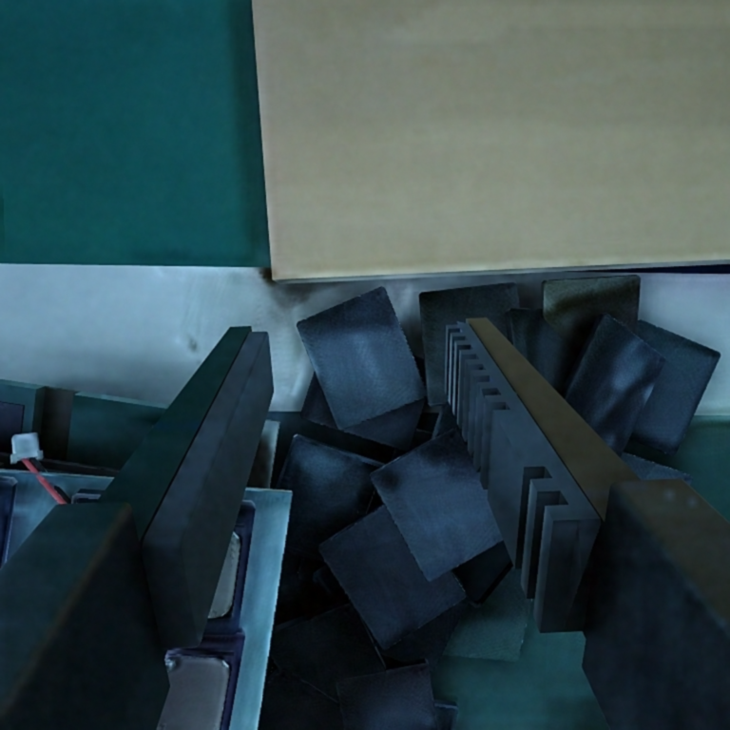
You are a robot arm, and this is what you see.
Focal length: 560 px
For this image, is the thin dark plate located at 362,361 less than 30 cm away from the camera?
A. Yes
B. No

A.

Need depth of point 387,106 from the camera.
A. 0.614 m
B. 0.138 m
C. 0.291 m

B.

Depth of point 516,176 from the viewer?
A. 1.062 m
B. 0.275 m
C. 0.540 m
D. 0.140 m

D.

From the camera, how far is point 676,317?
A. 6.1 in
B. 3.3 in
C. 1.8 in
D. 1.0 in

A.

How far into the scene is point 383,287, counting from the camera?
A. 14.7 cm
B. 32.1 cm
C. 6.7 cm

A.

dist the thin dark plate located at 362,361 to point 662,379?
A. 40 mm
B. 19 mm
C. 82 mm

C.

